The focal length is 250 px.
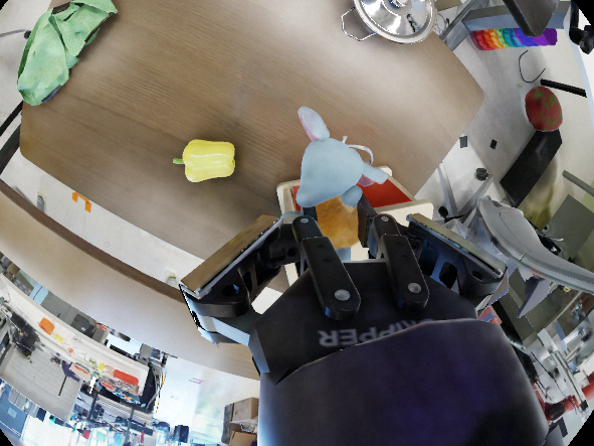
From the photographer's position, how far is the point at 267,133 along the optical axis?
10.63 inches

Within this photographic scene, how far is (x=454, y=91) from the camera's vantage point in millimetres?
246

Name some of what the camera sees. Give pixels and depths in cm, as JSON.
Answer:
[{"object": "silver pot lid", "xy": [377, 3], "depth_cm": 16.7}, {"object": "green cloth", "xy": [68, 54], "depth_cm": 15.8}, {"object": "yellow bell pepper", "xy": [222, 161], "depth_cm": 24.7}, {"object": "plush toy", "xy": [323, 171], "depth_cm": 13.5}]

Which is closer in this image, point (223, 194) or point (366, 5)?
point (366, 5)

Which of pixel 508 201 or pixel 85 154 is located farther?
pixel 508 201

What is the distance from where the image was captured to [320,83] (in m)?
0.242

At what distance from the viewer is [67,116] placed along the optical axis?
217 mm

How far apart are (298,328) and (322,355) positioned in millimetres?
12

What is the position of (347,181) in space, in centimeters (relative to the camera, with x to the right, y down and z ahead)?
(2.9, -2.4, 14.0)

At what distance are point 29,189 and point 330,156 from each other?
6.356 feet

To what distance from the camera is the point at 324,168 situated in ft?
0.444

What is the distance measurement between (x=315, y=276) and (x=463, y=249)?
7.1 cm

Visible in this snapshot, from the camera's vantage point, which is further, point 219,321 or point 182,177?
point 182,177

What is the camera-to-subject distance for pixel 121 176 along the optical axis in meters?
0.278

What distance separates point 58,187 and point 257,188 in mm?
1485

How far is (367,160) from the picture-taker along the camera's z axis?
0.969 ft

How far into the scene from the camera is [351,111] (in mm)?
261

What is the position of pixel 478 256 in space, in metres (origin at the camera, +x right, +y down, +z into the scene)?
(0.081, 0.015, 0.088)
